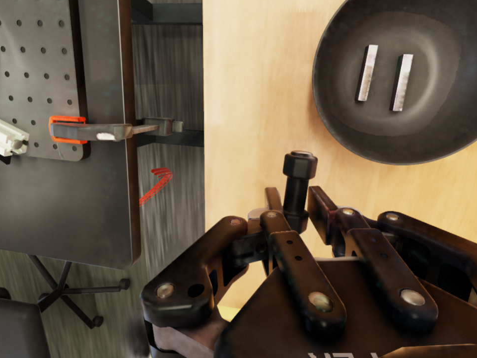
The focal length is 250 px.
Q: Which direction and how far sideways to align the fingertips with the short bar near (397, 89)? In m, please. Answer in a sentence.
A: I'd say 0.13 m right.
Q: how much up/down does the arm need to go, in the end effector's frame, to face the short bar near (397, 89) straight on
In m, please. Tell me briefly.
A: A correction of 0.07 m up.
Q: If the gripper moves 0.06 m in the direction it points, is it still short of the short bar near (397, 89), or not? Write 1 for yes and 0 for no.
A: 1
